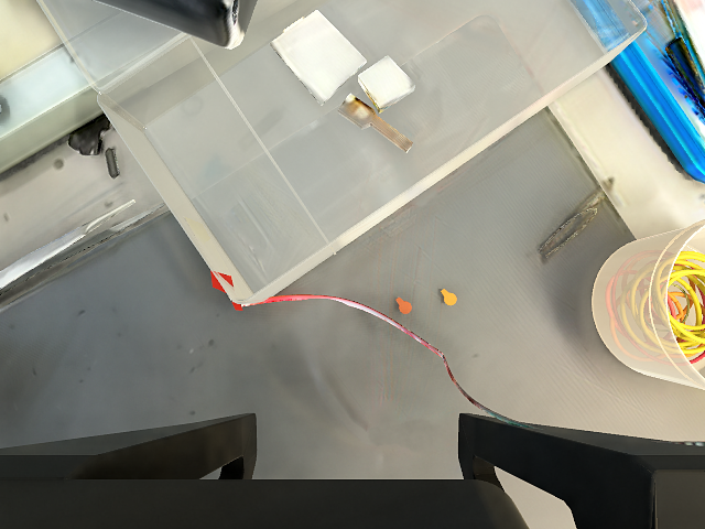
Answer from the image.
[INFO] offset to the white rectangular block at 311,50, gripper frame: 2.1 centimetres left / 14.5 centimetres up / 8.3 centimetres forward
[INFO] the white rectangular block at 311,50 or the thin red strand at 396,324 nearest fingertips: The thin red strand
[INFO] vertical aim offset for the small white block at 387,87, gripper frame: 12.5 centimetres up
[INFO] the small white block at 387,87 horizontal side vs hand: Right
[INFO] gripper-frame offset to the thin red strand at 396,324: 1.6 centimetres right / 2.2 centimetres up / 4.8 centimetres forward
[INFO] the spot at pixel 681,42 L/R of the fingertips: Right
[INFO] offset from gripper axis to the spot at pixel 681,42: 15.2 centimetres right / 14.8 centimetres up
